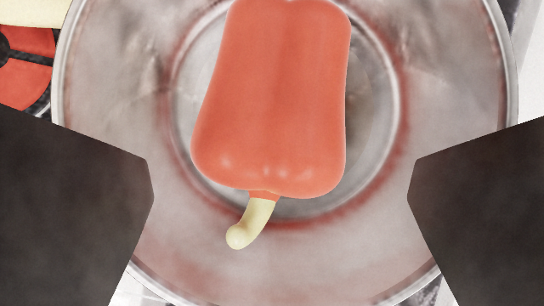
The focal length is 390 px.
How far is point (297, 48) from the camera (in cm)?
10.5
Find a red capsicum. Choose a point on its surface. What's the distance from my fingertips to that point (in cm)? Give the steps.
Where the fingertips would meet: pixel (280, 177), depth ≈ 9.0 cm
Red capsicum: pixel (287, 49), depth ≈ 10.6 cm
Forward = object depth − fingertip depth = 10.6 − 9.0 = 1.6 cm
Right of the fingertips ≈ 0.2 cm
Down from the fingertips ≈ -3.4 cm
Distance = √(forward² + right² + down²) = √(1.6² + 0.2² + (-3.4)²) = 3.8 cm
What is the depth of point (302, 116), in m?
0.102
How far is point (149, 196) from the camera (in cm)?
8.9
